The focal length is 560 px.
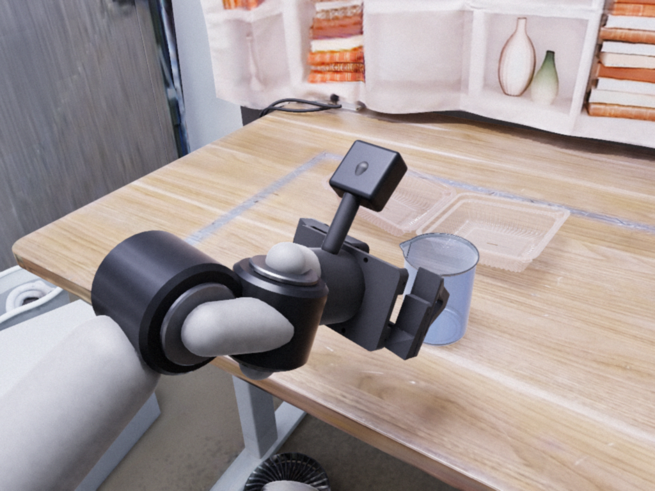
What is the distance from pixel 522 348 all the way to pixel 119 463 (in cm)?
126.9

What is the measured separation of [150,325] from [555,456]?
14.05 inches

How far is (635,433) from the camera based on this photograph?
1.545 feet

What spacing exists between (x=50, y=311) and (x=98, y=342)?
1.436 metres

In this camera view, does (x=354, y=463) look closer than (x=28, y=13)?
Yes

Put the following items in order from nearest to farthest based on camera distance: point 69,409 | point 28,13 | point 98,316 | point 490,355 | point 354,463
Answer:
point 69,409 → point 98,316 → point 490,355 → point 354,463 → point 28,13

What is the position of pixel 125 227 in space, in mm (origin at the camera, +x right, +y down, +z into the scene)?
(-285, -26, 788)

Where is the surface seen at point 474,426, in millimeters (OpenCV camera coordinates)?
(127, 157, 483)

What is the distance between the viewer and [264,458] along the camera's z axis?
1.434 m

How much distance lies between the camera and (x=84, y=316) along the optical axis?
1.520 m

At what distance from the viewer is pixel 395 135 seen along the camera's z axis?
1030 mm

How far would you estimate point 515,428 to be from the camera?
0.480 metres

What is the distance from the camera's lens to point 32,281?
172.5 centimetres

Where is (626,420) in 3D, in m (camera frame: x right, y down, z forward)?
(0.258, 0.152, 0.482)

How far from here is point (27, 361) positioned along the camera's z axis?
1381 millimetres

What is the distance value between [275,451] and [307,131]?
0.861 metres

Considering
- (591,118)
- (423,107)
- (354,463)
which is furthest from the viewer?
(354,463)

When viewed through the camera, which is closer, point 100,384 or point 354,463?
point 100,384

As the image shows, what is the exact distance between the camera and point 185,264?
0.277 metres

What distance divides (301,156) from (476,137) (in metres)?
0.320

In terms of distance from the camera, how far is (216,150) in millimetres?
1003

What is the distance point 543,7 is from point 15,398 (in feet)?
2.956

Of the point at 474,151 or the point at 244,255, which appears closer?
the point at 244,255
